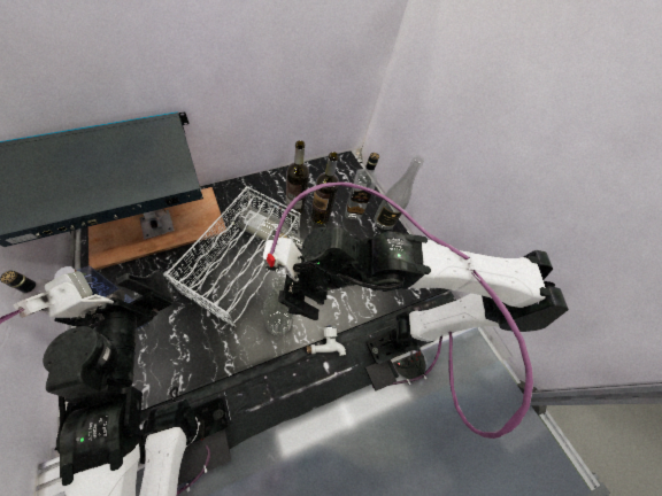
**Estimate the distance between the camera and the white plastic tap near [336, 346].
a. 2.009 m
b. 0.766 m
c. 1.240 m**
b

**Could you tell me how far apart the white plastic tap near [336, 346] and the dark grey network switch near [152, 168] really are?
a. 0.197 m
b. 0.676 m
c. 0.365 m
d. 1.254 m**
b

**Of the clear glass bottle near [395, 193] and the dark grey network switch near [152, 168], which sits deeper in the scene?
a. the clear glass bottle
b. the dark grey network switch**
a

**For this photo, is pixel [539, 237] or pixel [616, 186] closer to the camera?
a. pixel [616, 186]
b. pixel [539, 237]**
a

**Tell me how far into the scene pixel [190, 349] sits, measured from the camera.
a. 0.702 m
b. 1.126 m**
a

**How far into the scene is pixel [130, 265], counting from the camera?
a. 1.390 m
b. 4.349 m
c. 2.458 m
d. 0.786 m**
d

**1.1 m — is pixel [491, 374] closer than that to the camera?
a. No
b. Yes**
b

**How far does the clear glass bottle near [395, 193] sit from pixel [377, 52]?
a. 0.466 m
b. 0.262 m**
a

